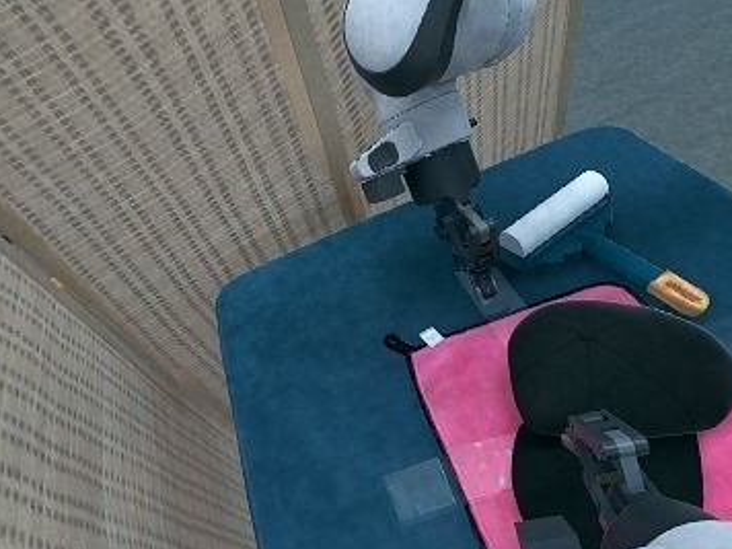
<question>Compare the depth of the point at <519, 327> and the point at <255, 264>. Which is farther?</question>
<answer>The point at <255, 264>.</answer>
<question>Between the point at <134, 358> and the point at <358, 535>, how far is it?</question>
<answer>About 50.5cm.</answer>
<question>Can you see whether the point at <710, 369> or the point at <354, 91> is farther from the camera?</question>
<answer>The point at <354, 91>.</answer>
